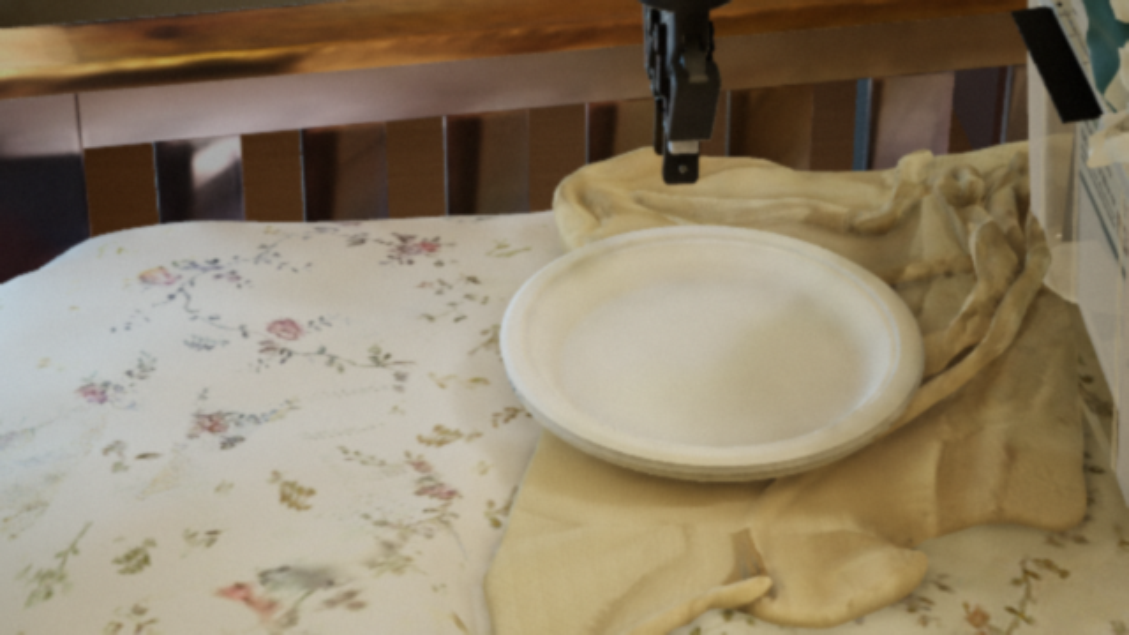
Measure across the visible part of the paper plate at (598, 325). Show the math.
Physical size ≈ 25.2 cm
Edge pixels: (500, 345), (920, 345)
Apparent size = 920 - 500 = 420 px
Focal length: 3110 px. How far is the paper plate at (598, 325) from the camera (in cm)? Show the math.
Distance from the camera = focal length × physical size / apparent size = 3110 × 25.2 / 420 = 186.6 cm
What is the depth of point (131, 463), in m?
1.81
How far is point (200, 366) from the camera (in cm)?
190.7
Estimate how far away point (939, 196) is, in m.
2.01
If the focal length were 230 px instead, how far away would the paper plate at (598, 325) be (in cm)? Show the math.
Distance from the camera = focal length × physical size / apparent size = 230 × 25.2 / 420 = 13.8 cm
